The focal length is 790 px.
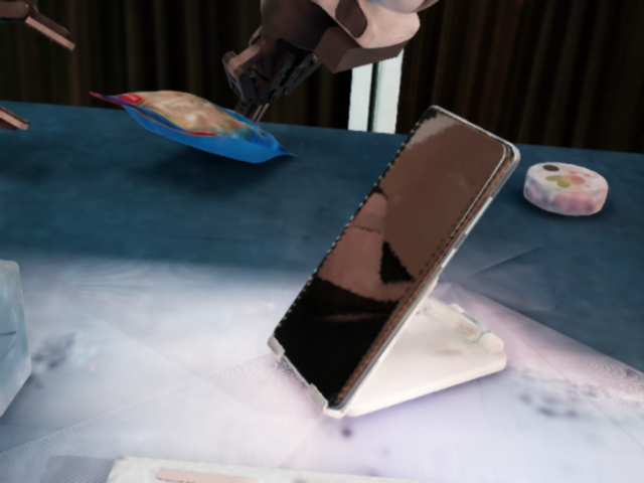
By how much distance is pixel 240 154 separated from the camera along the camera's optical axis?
0.674 meters

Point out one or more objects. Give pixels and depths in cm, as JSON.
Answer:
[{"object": "black smartphone", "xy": [426, 174], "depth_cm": 41.7}, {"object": "snack bag", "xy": [170, 120], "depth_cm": 63.7}]

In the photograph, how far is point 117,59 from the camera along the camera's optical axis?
1032 mm

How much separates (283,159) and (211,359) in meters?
0.320

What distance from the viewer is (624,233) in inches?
25.52

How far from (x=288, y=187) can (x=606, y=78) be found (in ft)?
2.195

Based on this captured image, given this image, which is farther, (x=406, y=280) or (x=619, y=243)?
(x=619, y=243)

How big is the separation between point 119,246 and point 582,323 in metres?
0.326

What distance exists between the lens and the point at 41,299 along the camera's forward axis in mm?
502

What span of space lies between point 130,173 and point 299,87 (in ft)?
1.294

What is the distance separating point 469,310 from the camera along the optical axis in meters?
0.526

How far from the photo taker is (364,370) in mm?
397

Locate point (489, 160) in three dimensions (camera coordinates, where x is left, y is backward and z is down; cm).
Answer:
(-8.3, -39.1, -4.0)

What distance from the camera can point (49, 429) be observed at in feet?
1.305

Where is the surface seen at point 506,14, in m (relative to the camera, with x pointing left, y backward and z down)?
(-0.244, -1.044, -0.300)

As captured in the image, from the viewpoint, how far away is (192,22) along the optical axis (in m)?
1.001

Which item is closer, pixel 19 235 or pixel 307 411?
pixel 307 411

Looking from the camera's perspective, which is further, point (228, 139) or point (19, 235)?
point (228, 139)
